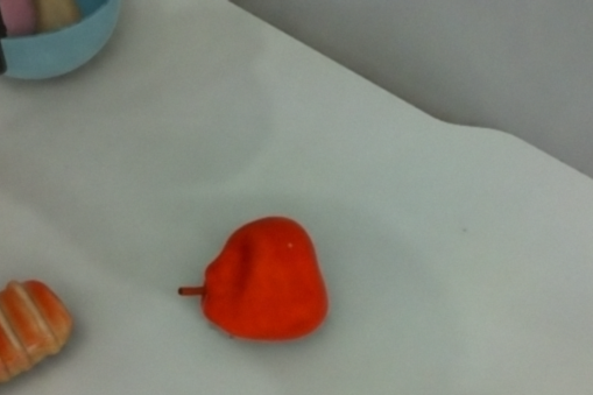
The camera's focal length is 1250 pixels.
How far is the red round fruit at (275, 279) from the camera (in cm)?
81.0
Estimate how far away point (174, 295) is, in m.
0.88
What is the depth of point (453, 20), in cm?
92.5
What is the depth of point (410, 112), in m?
0.97
